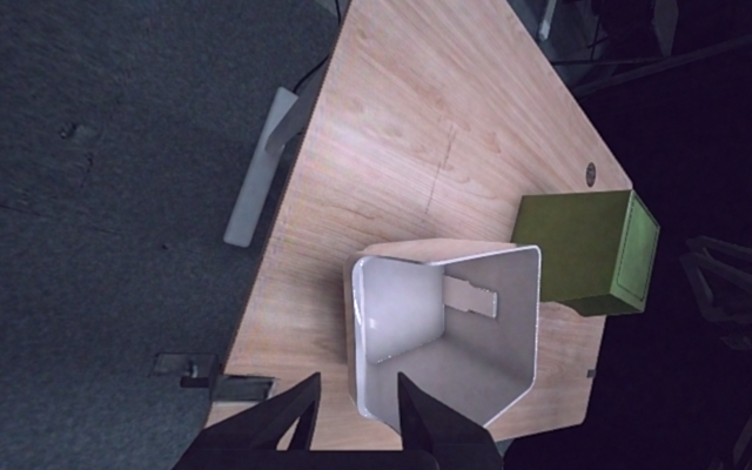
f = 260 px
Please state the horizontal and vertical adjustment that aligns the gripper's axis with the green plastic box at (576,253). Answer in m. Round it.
Go 0.25 m right and 0.04 m up.
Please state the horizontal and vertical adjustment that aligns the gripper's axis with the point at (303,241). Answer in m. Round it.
Go 0.05 m left and 0.07 m up.
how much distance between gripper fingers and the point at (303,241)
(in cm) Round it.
Approximately 12 cm.
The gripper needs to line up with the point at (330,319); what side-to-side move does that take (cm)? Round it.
That's 3 cm left.
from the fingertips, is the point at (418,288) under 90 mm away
Nope
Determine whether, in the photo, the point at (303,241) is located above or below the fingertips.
The point at (303,241) appears above the fingertips in the photo.
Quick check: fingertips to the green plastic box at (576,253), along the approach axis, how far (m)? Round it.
The green plastic box at (576,253): 0.18 m.
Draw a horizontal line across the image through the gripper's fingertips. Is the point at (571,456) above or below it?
The point at (571,456) appears below the gripper's fingertips in the image.
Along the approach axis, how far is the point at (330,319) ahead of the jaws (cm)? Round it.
Around 10 cm forward.
